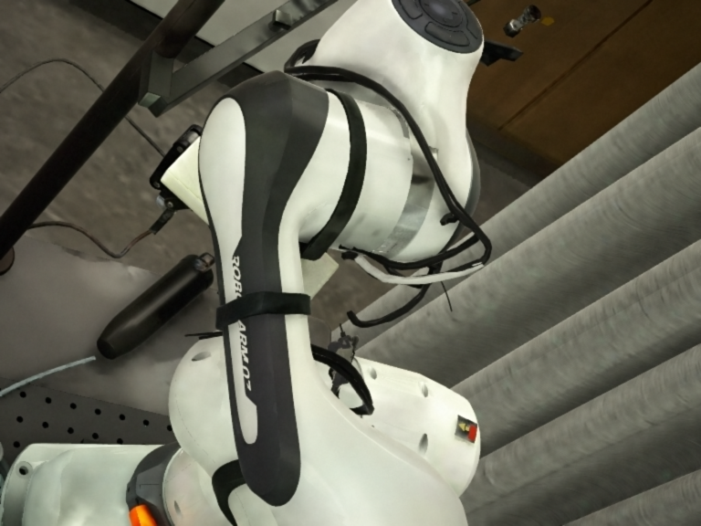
Looking at this photo, would you say the surface at (x=425, y=516) is nearer to the camera than the black cylinder at (x=113, y=341)?
=> yes
Looking at this photo, would you say the surface at (x=267, y=392) is nearer to the camera than the surface at (x=461, y=399)?
=> yes
Looking at this photo, would you say the surface at (x=156, y=322) is nearer to the camera than the surface at (x=356, y=268)?
=> yes
Where along the depth axis is the surface at (x=615, y=520), counting from the camera in meters? A rough figure will do.
=> approximately 1.7 metres
